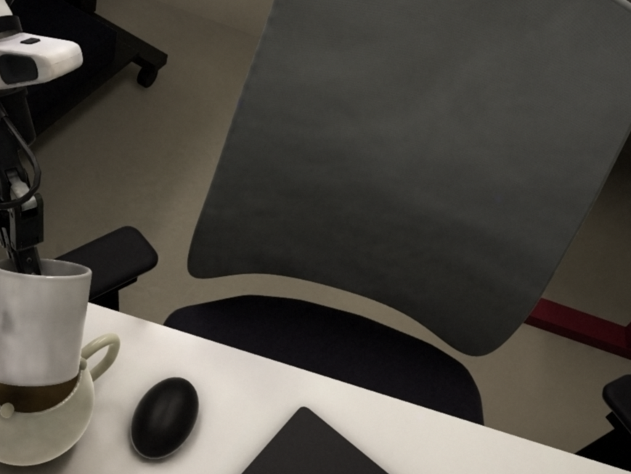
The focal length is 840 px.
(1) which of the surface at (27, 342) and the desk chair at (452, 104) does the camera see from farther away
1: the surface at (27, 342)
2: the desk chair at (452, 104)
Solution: 2
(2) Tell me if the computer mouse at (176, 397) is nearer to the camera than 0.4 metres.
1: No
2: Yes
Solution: 1
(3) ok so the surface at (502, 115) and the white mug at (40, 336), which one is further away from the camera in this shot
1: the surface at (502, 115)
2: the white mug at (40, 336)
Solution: 1
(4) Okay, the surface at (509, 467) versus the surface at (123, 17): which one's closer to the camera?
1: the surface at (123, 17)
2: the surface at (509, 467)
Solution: 2
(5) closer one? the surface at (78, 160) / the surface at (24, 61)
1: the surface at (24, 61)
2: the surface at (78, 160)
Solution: 1
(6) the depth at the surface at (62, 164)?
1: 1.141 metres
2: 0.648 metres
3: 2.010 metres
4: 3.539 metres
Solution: 3
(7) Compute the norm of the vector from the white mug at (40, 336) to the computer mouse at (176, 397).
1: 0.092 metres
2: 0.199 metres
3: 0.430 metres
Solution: 2
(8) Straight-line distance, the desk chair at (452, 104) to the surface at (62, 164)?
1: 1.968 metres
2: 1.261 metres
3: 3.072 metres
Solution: 2
